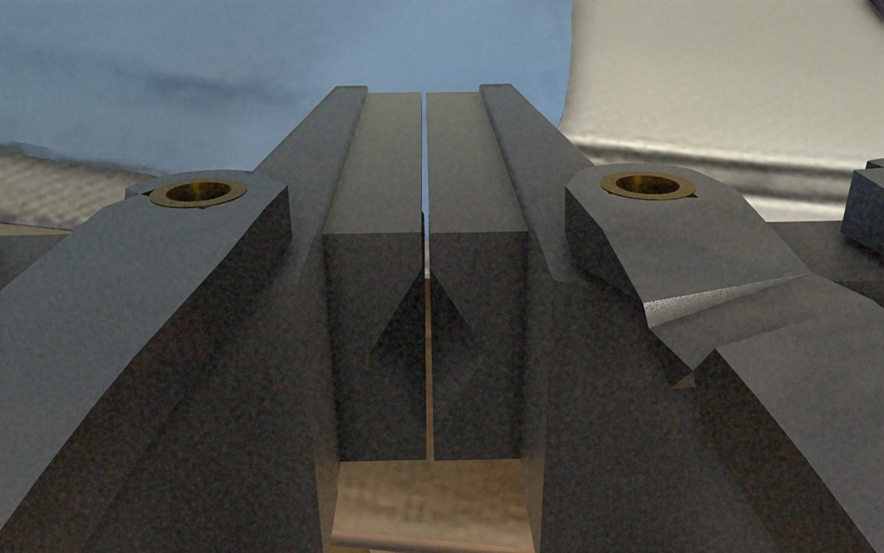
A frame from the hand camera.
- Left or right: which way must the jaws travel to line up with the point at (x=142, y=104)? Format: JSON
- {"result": "left"}
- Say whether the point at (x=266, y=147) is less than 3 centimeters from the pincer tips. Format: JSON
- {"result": false}
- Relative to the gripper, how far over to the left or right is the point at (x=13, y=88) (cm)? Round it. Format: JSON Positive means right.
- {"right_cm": -10}
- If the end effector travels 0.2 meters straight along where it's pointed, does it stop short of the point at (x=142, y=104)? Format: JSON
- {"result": false}
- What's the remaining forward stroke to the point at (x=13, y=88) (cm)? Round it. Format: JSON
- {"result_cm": 8}
